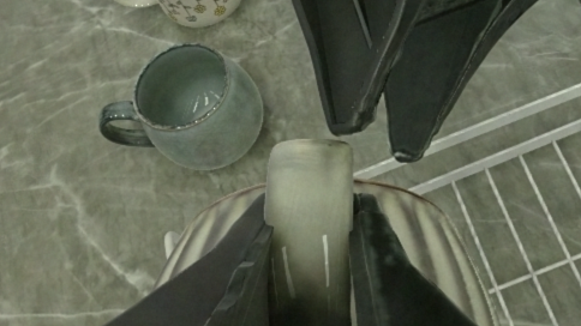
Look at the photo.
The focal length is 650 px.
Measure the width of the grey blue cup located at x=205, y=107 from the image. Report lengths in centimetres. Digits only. 11
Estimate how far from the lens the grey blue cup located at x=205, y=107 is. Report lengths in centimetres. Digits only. 60
